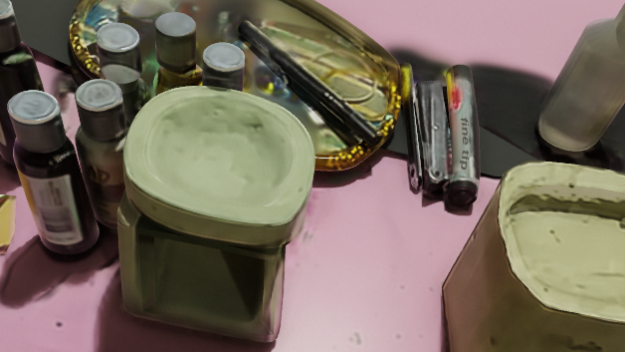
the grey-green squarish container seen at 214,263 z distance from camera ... 14.4 inches
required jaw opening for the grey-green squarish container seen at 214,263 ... 3.1 inches
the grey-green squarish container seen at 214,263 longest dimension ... 4.6 inches
